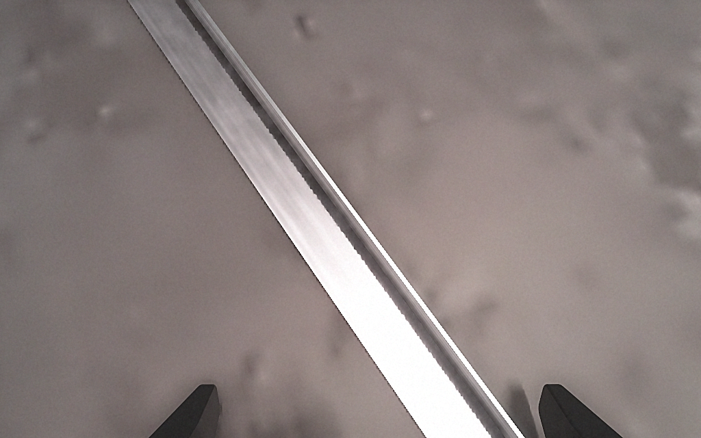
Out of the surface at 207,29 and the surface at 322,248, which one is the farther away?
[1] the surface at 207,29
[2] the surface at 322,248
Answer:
1
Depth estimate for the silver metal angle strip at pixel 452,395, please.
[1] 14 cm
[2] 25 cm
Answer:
1
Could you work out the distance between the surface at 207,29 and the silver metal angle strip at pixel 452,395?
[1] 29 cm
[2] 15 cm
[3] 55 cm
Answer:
2
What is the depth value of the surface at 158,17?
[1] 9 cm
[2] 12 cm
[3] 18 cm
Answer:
3
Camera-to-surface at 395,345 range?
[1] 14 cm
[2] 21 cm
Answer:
1
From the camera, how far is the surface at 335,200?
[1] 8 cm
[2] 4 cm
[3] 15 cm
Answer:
3
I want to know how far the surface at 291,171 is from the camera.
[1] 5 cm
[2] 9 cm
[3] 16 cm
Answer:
3
